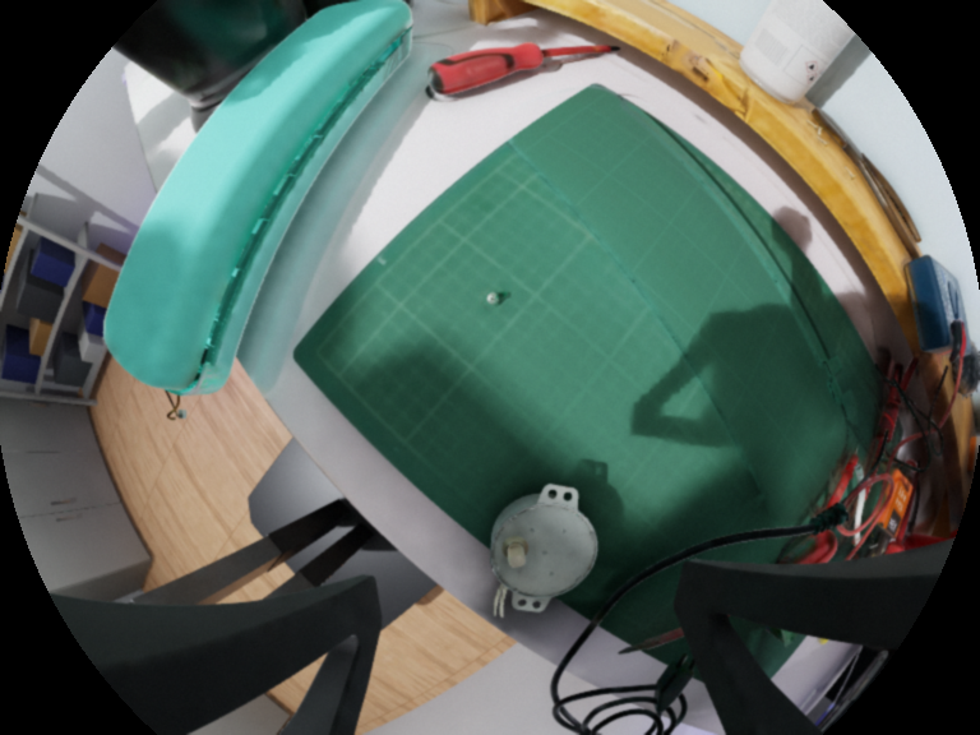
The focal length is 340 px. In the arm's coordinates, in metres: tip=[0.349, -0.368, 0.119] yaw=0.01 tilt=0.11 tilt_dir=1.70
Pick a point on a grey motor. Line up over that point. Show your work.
Grey motor: at (542, 539)
Where the gripper would land: (512, 497)
Error right in the image: about 0.013 m
Error up in the image: about -0.014 m
Image right, in the arm's axes = (cos(yaw), sin(yaw)) = (cos(0.01), sin(0.01)) = (1.000, 0.010)
Image up, in the arm's axes = (-sin(yaw), cos(yaw)) = (-0.010, 1.000)
Move = error right * image right + error up * image up = 0.013 * (1.000, 0.010) + (-0.014) * (-0.010, 1.000) = (0.013, -0.014) m
Goal = tip + move = (0.349, -0.368) + (0.013, -0.014) = (0.362, -0.382) m
Length of the move = sqrt(0.013^2 + (-0.014)^2) = 0.019 m
Already lined up (within 0.02 m)? 0.019 < 0.02, so yes
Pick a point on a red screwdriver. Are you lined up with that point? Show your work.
Red screwdriver: at (498, 63)
Where the gripper would land: (512, 497)
Error right in the image: about -0.005 m
Error up in the image: about 0.286 m
Image right, in the arm's axes = (cos(yaw), sin(yaw)) = (cos(0.01), sin(0.01)) = (1.000, 0.010)
Image up, in the arm's axes = (-sin(yaw), cos(yaw)) = (-0.010, 1.000)
Move = error right * image right + error up * image up = -0.005 * (1.000, 0.010) + 0.286 * (-0.010, 1.000) = (-0.008, 0.286) m
Goal = tip + move = (0.349, -0.368) + (-0.008, 0.286) = (0.341, -0.082) m
Length of the move = sqrt((-0.008)^2 + 0.286^2) = 0.286 m
Lined up (within 0.02 m)? 0.286 >= 0.02, so no
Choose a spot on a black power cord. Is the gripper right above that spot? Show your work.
Black power cord: at (676, 678)
Where the gripper would land: (512, 497)
Error right in the image: about 0.107 m
Error up in the image: about -0.134 m
Image right, in the arm's axes = (cos(yaw), sin(yaw)) = (cos(0.01), sin(0.01)) = (1.000, 0.010)
Image up, in the arm's axes = (-sin(yaw), cos(yaw)) = (-0.010, 1.000)
Move = error right * image right + error up * image up = 0.107 * (1.000, 0.010) + (-0.134) * (-0.010, 1.000) = (0.108, -0.133) m
Goal = tip + move = (0.349, -0.368) + (0.108, -0.133) = (0.457, -0.501) m
Length of the move = sqrt(0.108^2 + (-0.133)^2) = 0.171 m
Lined up (within 0.02 m)? 0.171 >= 0.02, so no
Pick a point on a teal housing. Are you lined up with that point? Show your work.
Teal housing: at (315, 55)
Where the gripper would land: (512, 497)
Error right in the image: about -0.123 m
Error up in the image: about 0.260 m
Image right, in the arm's axes = (cos(yaw), sin(yaw)) = (cos(0.01), sin(0.01)) = (1.000, 0.010)
Image up, in the arm's axes = (-sin(yaw), cos(yaw)) = (-0.010, 1.000)
Move = error right * image right + error up * image up = -0.123 * (1.000, 0.010) + 0.260 * (-0.010, 1.000) = (-0.126, 0.259) m
Goal = tip + move = (0.349, -0.368) + (-0.126, 0.259) = (0.223, -0.109) m
Length of the move = sqrt((-0.126)^2 + 0.259^2) = 0.288 m
Lined up (within 0.02 m)? 0.288 >= 0.02, so no
